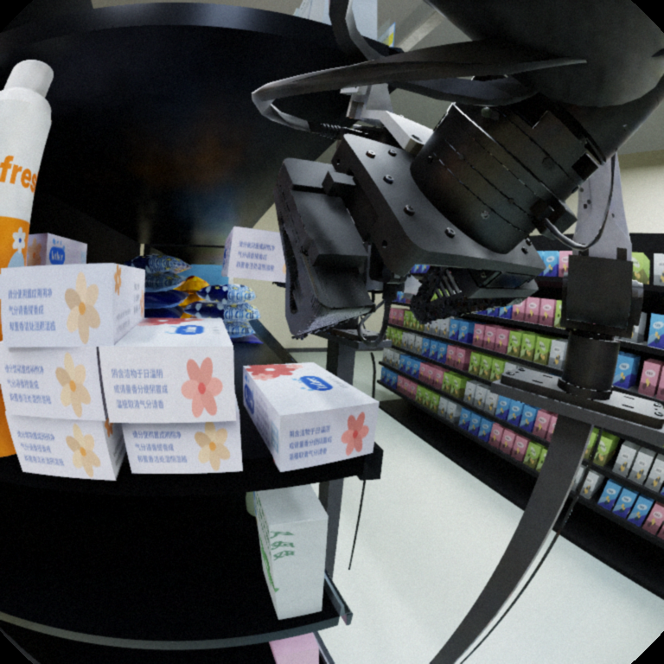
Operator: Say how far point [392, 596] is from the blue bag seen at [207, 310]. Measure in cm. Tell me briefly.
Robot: About 132.4 centimeters.
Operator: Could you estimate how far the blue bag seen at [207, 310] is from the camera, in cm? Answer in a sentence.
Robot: The depth is 43.8 centimeters.
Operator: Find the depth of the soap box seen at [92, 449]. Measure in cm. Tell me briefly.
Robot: 10.8 centimeters from the camera.
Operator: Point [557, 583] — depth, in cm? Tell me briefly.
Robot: Close to 81.7 centimeters.
